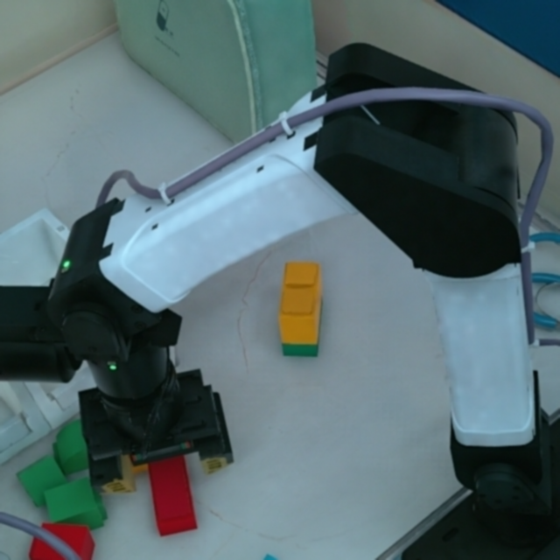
- How much further from the camera does the surface at (248, 427) appear to be than the surface at (330, 114)? Roughly is fine. Reply in plain English.
- Seen from the camera, the surface at (248, 427) lies further off than the surface at (330, 114) by about 16 inches.
- What depth does the camera see the surface at (559, 502) at? Roughly is fine. Reply in plain English.
- As far as I can tell, the surface at (559, 502) is 37 inches from the camera.
- I want to know how far the large red toy brick located at (177, 484) is from the camera. Roughly is fine. Reply in plain English.
- The depth of the large red toy brick located at (177, 484) is 39 inches.
- depth from camera for the surface at (158, 10)
Roughly is fine. Reply in plain English.
- The camera sees the surface at (158, 10) at a depth of 49 inches.
- The small green toy brick located at (48, 479) from the yellow-orange toy brick located at (300, 306), distance? Roughly is fine. Reply in plain English.
- The straight-line distance between the small green toy brick located at (48, 479) and the yellow-orange toy brick located at (300, 306) is 10 inches.
- What distance separates the large red toy brick located at (177, 484) from the surface at (248, 427)? Roughly is fine. Reply in plain English.
- Going straight from the large red toy brick located at (177, 484) to the surface at (248, 427) covers 4 inches.
